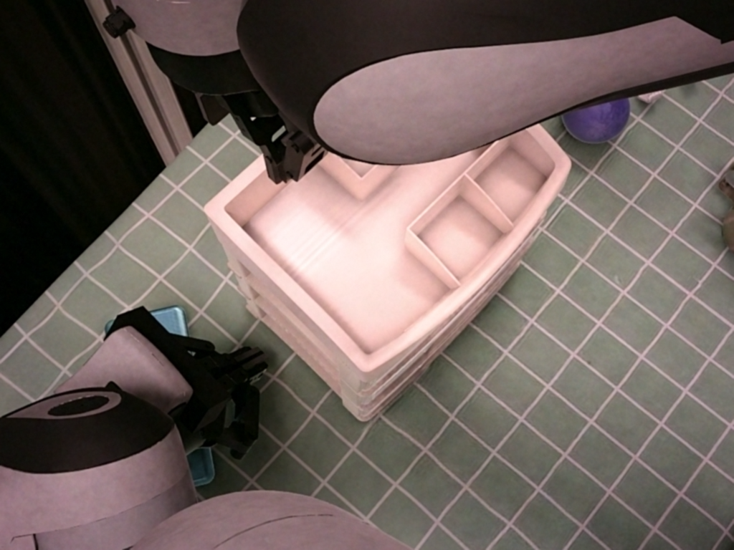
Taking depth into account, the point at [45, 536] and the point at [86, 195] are 82 centimetres apart.
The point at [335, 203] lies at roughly 63 centimetres from the camera.
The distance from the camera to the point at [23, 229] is 101 centimetres.
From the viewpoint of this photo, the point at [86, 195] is 119 centimetres away.
